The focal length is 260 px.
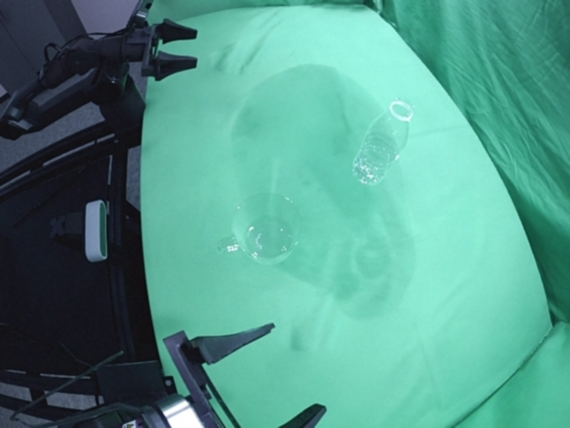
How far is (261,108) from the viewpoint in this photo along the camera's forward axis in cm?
50.0

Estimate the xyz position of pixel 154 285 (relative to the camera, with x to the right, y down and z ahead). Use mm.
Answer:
(-204, 112, 370)

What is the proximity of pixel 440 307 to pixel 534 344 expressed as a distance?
293 mm

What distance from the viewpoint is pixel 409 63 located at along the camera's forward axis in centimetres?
58.8

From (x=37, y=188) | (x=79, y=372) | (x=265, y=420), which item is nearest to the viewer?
(x=265, y=420)

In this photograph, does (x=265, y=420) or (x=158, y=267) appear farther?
(x=158, y=267)

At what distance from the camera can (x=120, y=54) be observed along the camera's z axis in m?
0.346

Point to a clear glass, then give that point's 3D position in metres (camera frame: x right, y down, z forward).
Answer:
[259, 228], at (-0.039, 0.022, 0.401)

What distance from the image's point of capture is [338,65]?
56.2cm

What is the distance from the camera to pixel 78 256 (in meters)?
0.439

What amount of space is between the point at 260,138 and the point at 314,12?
1.845ft

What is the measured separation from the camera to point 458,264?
39.2 centimetres

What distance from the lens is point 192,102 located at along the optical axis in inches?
19.93

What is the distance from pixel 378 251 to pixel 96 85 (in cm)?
58.7

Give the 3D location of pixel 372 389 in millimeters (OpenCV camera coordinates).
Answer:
(130, 262, 320)

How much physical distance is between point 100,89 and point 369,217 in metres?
0.546

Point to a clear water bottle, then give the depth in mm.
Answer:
[376, 155], 356 mm

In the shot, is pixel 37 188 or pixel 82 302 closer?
pixel 82 302

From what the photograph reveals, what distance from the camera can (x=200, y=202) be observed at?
1.388 ft
